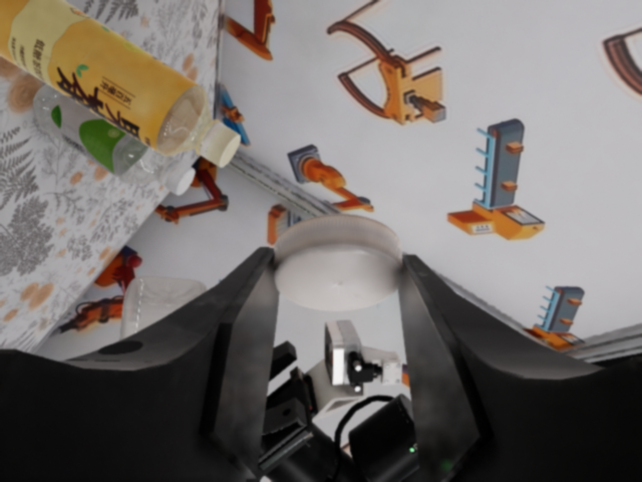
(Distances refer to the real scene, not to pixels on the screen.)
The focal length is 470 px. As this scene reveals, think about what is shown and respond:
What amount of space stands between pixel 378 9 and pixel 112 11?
33.3cm

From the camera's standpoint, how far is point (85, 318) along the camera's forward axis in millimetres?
890

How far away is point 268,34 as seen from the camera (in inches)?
29.78

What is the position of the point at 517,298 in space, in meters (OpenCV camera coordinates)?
(0.423, 0.124, 1.012)

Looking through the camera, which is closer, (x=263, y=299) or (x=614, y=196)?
(x=263, y=299)

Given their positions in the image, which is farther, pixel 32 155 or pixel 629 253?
pixel 629 253

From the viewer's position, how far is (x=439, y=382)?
0.09m

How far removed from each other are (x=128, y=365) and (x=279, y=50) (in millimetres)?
783

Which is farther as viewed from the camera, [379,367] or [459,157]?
[459,157]

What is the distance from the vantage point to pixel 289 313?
98.8 cm

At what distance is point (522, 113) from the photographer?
651 mm

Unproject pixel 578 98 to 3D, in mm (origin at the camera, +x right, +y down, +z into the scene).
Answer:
(326, -180, 595)

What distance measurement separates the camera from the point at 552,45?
1.831 feet

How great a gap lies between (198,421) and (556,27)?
0.61 meters

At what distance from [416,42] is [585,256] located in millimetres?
474

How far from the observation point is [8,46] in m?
0.35

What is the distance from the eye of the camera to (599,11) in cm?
50.6
